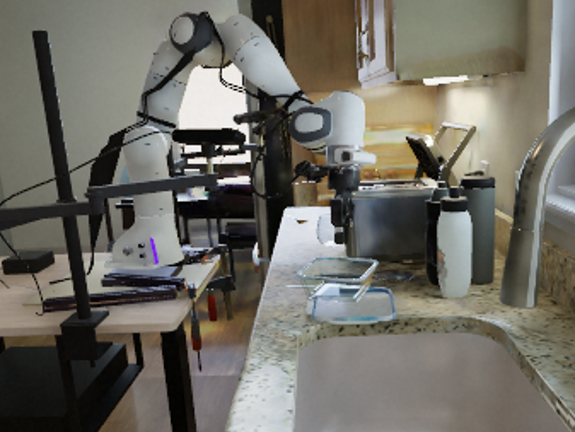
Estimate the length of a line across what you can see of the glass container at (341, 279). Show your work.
Physical size ≈ 16.0 cm
Opposite edges: (298, 277), (371, 281)
Apparent size = sqrt((371 - 298)^2 + (281 - 277)^2) = 73 px
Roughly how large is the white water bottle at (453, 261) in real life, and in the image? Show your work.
Physical size ≈ 18.3 cm
Opposite edges: (453, 213), (453, 297)
Apparent size = 297 - 213 = 84 px
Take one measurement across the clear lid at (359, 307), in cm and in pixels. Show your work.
Physical size ≈ 18.2 cm
Opposite edges: (310, 316), (394, 301)
Apparent size = sqrt((394 - 310)^2 + (316 - 301)^2) = 85 px
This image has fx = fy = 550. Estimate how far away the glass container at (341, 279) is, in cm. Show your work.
Distance from the camera = focal length * physical size / apparent size = 550 * 16.0 / 73 = 120.5 cm
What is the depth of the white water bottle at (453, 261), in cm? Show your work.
Distance from the camera = focal length * physical size / apparent size = 550 * 18.3 / 84 = 119.8 cm
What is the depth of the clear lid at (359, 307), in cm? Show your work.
Distance from the camera = focal length * physical size / apparent size = 550 * 18.2 / 85 = 117.8 cm
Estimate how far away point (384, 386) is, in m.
1.120
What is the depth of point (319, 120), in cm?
126.0
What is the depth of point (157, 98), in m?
1.458
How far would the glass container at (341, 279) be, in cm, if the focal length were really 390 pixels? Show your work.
Distance from the camera = focal length * physical size / apparent size = 390 * 16.0 / 73 = 85.5 cm
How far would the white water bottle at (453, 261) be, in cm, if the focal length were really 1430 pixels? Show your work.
Distance from the camera = focal length * physical size / apparent size = 1430 * 18.3 / 84 = 311.5 cm
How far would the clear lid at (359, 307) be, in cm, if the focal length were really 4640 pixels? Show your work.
Distance from the camera = focal length * physical size / apparent size = 4640 * 18.2 / 85 = 993.5 cm
